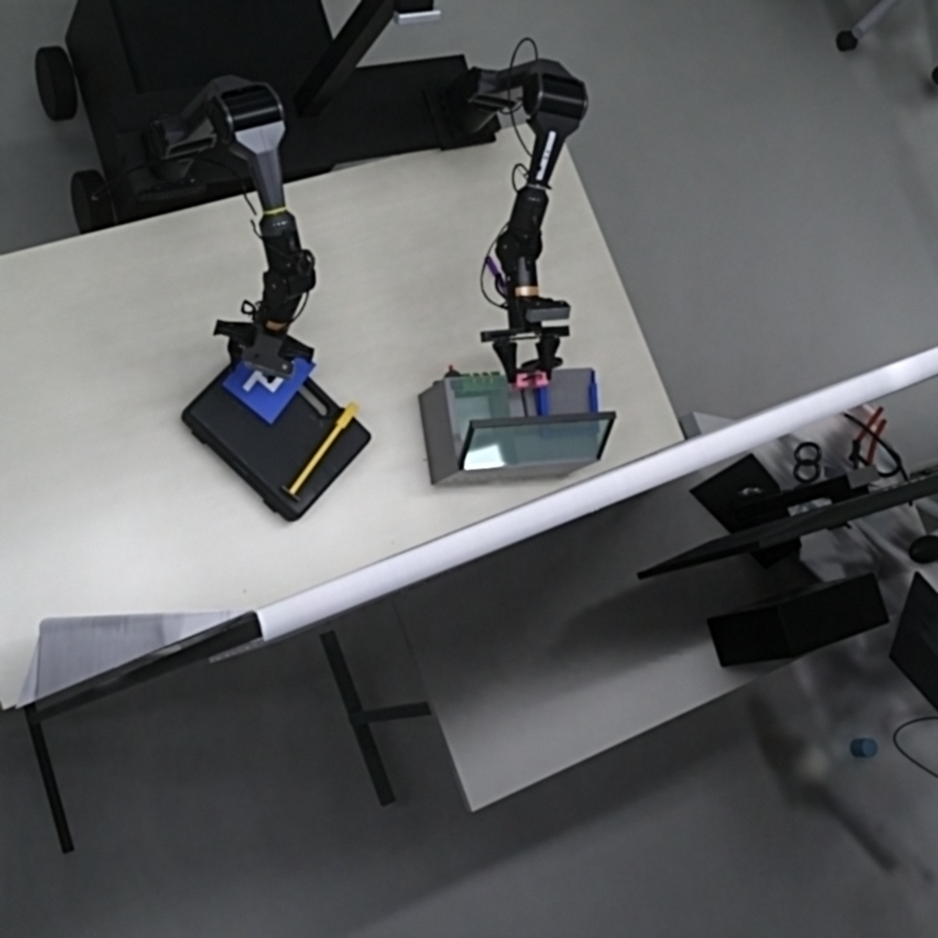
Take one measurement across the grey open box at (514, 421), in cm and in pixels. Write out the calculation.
Physical size: about 32.1 cm
Opposite edges: (424, 435), (597, 409)
Apparent size = sqrt((597 - 424)^2 + (435 - 409)^2) = 175 px
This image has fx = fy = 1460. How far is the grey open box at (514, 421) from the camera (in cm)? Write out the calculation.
Distance = focal length * physical size / apparent size = 1460 * 32.1 / 175 = 267.8 cm
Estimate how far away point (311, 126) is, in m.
2.690
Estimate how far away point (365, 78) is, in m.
2.757
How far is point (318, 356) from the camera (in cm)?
262.1
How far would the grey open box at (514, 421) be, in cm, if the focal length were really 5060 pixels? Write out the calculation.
Distance = focal length * physical size / apparent size = 5060 * 32.1 / 175 = 928.1 cm
